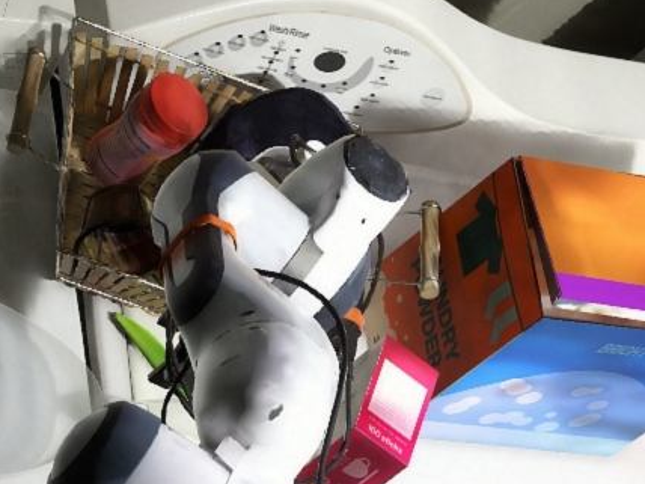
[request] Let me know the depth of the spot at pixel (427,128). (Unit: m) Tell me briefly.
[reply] Roughly 4.34 m.
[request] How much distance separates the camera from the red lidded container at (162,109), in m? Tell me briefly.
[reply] Approximately 4.03 m.
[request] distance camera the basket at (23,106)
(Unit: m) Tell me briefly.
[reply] 3.95 m from the camera.
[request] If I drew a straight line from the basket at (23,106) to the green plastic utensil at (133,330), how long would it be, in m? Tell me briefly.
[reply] Around 0.25 m, point to point.
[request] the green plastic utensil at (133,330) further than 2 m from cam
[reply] yes
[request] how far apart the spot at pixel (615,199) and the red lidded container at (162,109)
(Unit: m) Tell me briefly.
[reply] I'd say 0.44 m.
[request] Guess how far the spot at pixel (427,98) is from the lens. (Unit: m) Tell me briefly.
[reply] That's 4.31 m.
